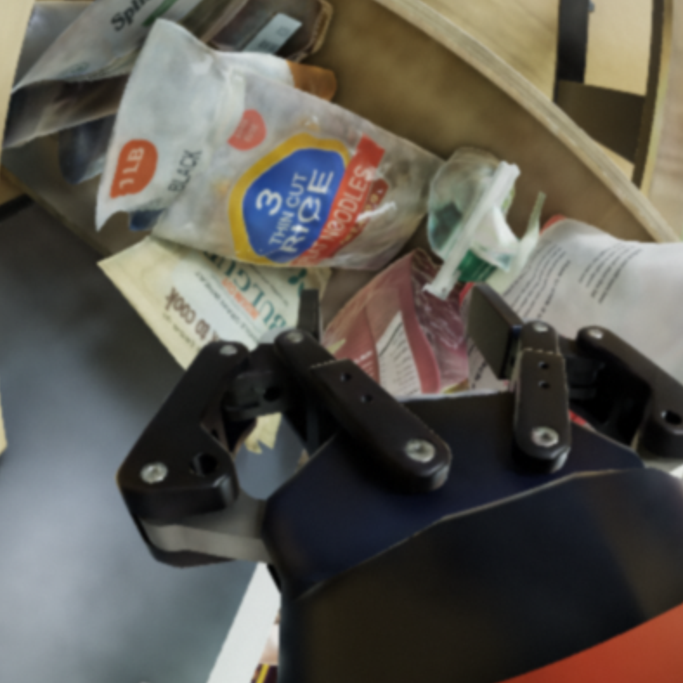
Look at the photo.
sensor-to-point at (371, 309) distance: 36.3 cm
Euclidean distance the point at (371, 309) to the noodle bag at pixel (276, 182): 14.1 cm
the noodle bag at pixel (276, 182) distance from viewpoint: 26.6 cm
